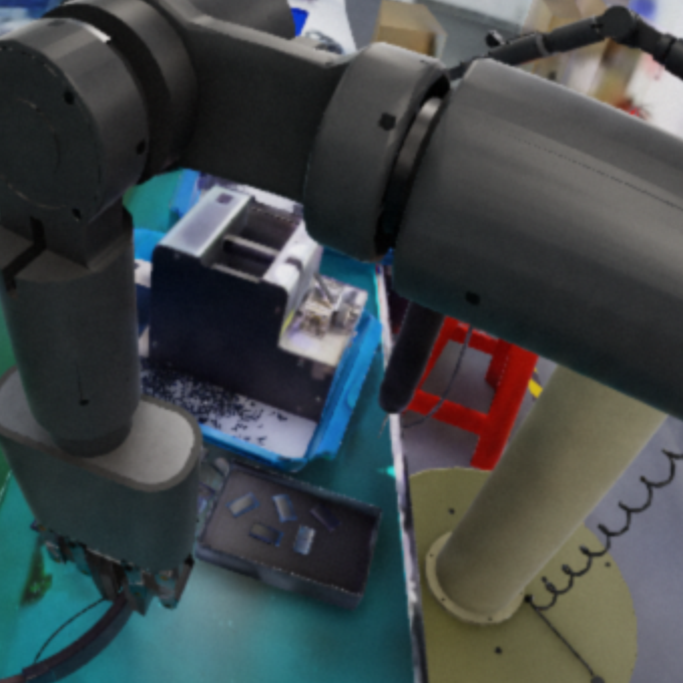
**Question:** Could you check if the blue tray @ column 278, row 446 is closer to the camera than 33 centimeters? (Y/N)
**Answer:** N

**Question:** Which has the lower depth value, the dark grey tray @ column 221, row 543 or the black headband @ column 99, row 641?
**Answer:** black headband

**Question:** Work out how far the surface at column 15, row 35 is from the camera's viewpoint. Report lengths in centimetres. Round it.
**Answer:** 14

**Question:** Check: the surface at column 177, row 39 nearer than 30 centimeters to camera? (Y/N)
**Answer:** Y

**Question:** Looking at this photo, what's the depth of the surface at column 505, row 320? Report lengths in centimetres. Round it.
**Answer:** 15

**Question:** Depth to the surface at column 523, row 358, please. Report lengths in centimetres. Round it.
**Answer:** 158

